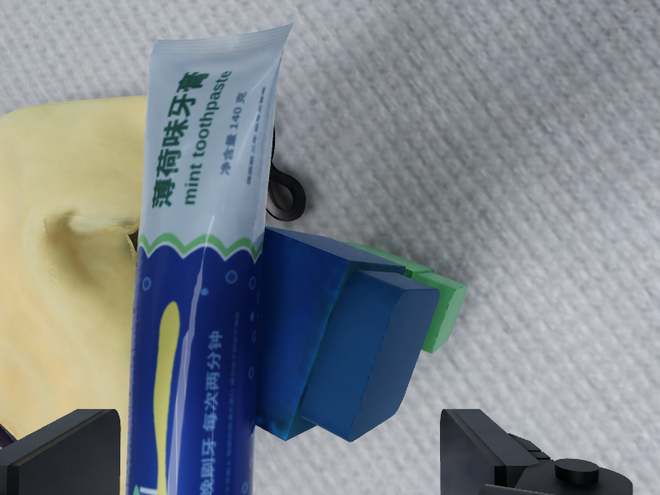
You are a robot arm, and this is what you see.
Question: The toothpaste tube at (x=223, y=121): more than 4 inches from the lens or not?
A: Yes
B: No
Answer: A

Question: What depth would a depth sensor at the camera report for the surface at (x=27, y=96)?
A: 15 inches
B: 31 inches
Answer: A

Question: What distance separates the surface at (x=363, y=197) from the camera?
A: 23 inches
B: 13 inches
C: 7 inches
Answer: B

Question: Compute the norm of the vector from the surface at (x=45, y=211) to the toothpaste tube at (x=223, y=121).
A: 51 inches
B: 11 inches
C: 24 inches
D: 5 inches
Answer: D

